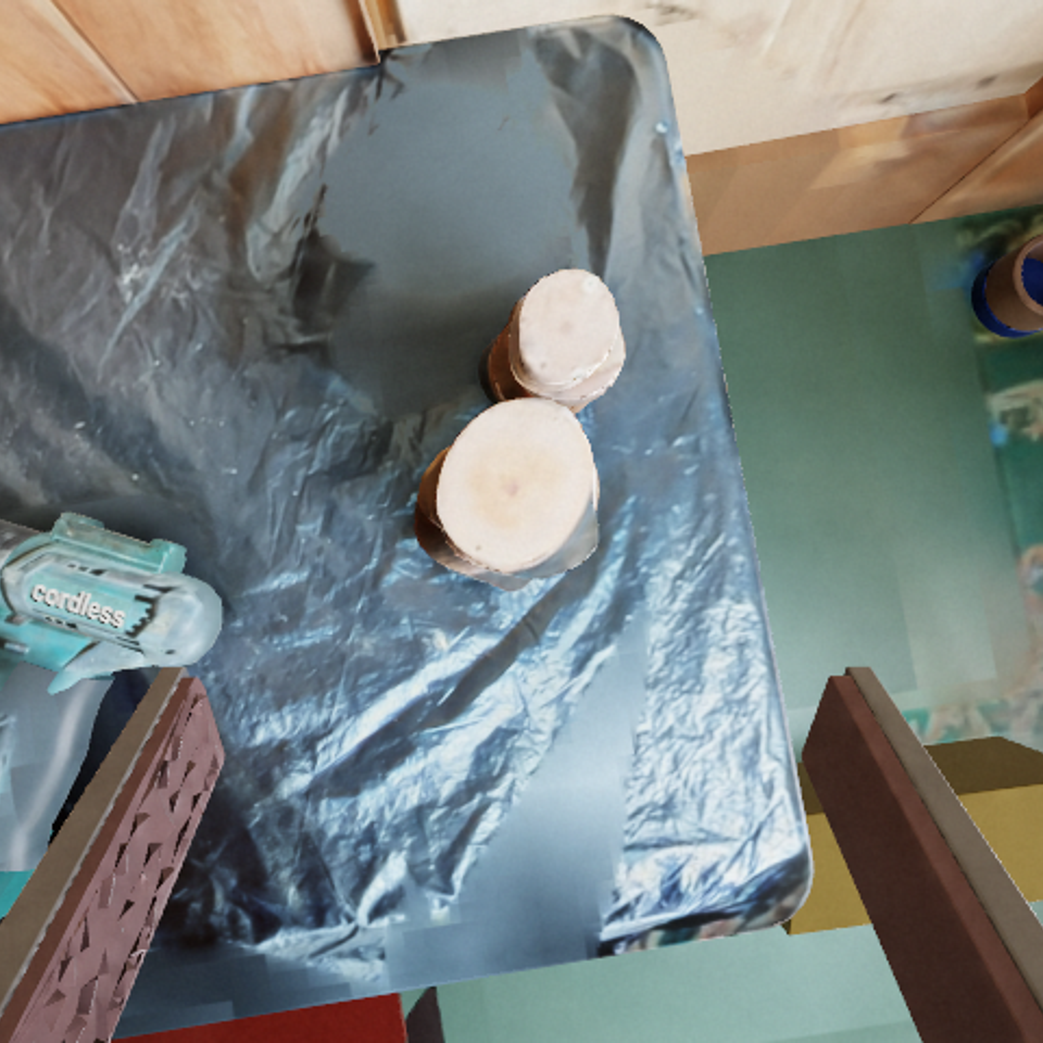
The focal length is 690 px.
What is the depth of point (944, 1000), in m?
0.08
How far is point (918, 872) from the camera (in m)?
0.08
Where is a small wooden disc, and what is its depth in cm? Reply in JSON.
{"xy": [546, 327], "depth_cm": 32.8}
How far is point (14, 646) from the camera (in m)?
0.35
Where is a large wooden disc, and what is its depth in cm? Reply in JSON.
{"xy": [544, 494], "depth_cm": 34.5}
